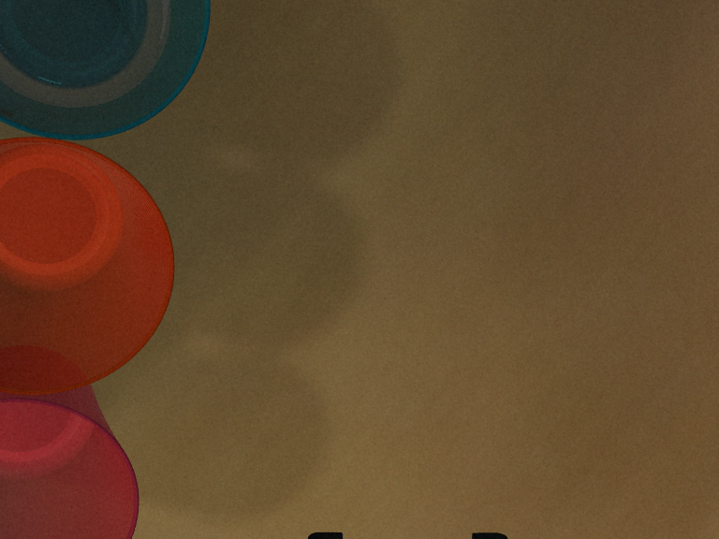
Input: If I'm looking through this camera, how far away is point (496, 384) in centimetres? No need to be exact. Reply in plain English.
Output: Close to 39 centimetres.
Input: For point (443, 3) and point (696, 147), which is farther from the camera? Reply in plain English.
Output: Point (696, 147).
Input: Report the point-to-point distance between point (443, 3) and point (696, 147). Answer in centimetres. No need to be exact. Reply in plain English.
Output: It's about 15 centimetres.
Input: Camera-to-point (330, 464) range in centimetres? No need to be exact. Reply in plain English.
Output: The camera is 37 centimetres from point (330, 464).
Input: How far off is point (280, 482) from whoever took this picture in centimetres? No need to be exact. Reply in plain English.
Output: About 36 centimetres.
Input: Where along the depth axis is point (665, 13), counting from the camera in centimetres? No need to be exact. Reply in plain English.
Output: Depth: 37 centimetres.
